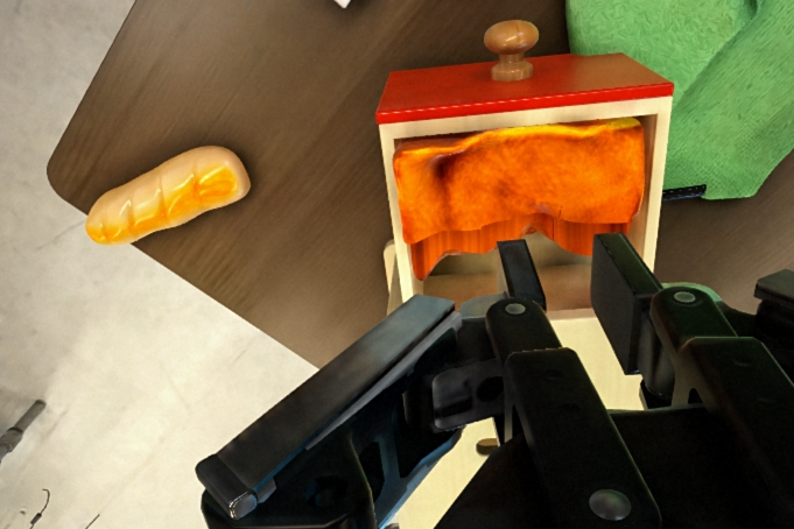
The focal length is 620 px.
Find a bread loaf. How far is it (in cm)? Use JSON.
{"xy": [169, 200], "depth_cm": 33.5}
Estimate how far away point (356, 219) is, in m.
0.366
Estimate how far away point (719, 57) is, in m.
0.314
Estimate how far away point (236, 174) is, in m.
0.334
